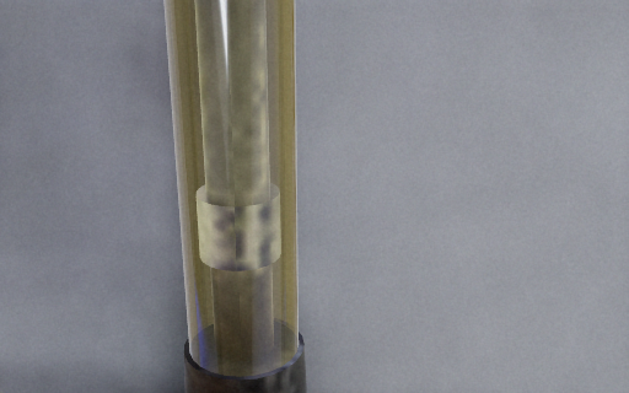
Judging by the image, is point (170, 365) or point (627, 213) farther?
point (627, 213)

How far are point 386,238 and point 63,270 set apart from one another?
1.56 inches

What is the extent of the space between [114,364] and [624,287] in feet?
0.283

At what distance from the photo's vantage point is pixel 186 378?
2.39 inches

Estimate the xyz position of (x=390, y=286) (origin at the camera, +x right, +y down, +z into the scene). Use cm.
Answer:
(1.0, 1.2, 9.3)

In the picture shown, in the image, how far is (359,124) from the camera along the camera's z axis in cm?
8.1

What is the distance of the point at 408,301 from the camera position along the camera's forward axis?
95 millimetres

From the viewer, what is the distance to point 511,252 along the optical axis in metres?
0.102

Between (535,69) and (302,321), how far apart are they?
4.5 centimetres

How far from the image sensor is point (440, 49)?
0.083m

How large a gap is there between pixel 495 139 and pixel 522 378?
4.4cm

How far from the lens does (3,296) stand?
0.068 metres

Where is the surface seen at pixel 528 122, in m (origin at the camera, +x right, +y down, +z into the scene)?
(0.029, -0.010, 0.095)

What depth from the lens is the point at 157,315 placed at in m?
0.077

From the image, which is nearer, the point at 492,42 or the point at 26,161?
the point at 26,161

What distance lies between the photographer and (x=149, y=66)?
68mm

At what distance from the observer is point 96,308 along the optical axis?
7.3cm

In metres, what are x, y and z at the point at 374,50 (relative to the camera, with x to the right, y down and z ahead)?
(0.007, -0.017, 0.079)

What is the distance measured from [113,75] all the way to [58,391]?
1.36 inches

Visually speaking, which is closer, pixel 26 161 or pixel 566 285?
pixel 26 161

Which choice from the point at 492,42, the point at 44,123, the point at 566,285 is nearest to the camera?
the point at 44,123

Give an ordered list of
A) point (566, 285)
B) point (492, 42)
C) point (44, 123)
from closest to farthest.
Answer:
1. point (44, 123)
2. point (492, 42)
3. point (566, 285)

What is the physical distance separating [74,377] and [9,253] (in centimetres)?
1.6
